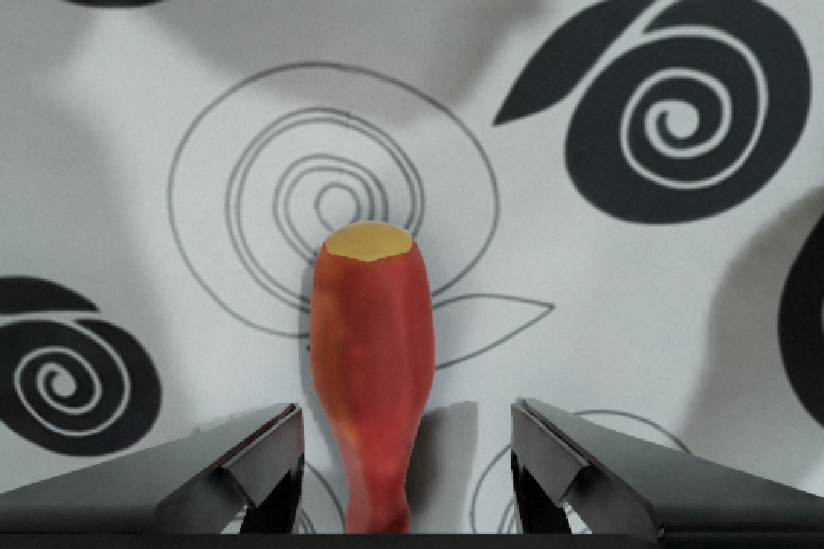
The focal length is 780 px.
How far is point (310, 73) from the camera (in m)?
0.16
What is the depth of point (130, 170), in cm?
16.5
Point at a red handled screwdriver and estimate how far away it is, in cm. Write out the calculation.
Position in the image: (383, 404)
Endpoints: (311, 377), (433, 377)
Span in pixels = 433 - 311 = 122 px
True span ≈ 2.5 cm
Depth = focal length · true span / span in pixels = 780 · 2.5 / 122 = 16.0 cm
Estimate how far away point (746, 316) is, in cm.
17.9
